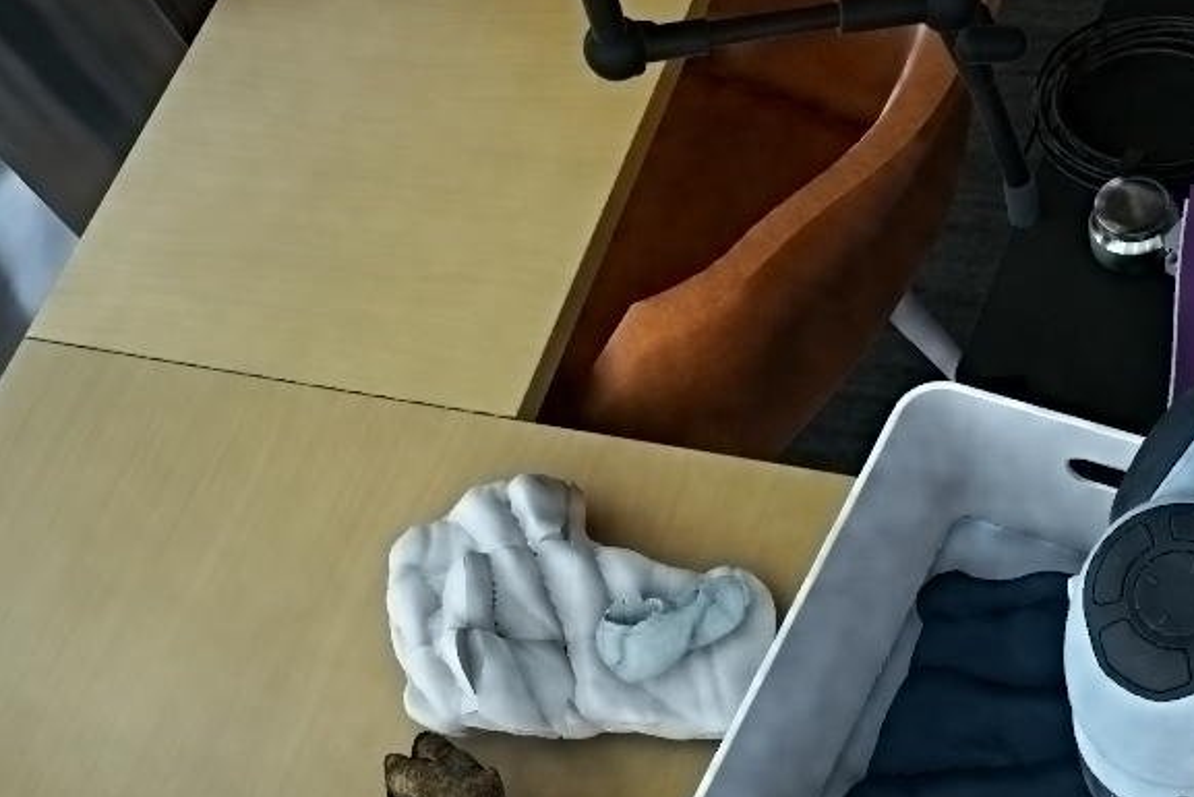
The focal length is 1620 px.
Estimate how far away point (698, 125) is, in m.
1.675
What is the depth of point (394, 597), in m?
1.067
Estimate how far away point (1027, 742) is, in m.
0.955
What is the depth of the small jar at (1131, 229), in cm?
109.1
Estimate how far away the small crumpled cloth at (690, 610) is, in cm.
103.0
